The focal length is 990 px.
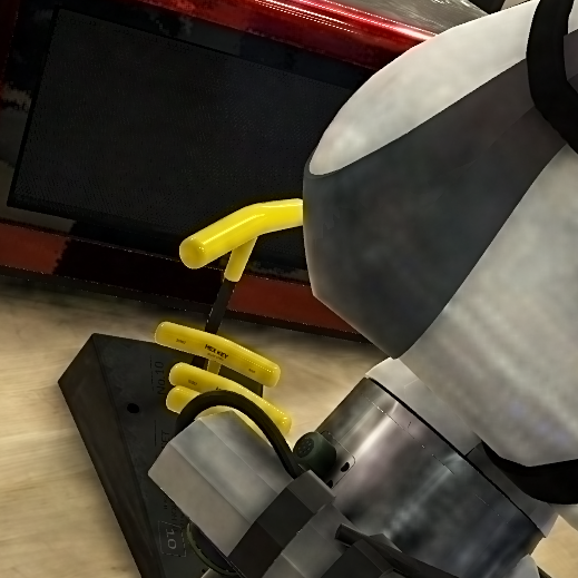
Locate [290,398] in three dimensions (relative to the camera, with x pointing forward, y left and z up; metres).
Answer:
(0.797, -0.001, -0.087)

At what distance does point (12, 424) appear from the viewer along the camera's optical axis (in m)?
0.654

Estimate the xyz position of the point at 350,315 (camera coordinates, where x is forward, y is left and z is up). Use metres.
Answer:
(0.265, -0.016, -0.007)

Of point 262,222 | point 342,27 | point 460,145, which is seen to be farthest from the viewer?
point 342,27

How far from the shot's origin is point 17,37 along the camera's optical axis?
2.169 ft

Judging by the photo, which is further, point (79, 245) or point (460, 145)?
point (79, 245)

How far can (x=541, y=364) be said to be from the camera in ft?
0.805

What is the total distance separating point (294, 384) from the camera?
2.677ft

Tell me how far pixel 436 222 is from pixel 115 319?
603mm

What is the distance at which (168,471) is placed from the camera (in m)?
0.294

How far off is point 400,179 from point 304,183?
0.141 ft

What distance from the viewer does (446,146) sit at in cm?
22.9

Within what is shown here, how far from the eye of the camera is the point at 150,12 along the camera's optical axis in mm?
675

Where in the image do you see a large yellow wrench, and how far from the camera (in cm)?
(228, 229), 58.0 cm

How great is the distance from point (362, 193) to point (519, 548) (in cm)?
16.6

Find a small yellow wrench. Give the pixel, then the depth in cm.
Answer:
(201, 343), 58.8 cm

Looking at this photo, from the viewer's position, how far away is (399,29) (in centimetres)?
73.0

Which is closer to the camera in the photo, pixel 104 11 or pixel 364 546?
pixel 364 546

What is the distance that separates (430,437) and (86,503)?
13.31 inches
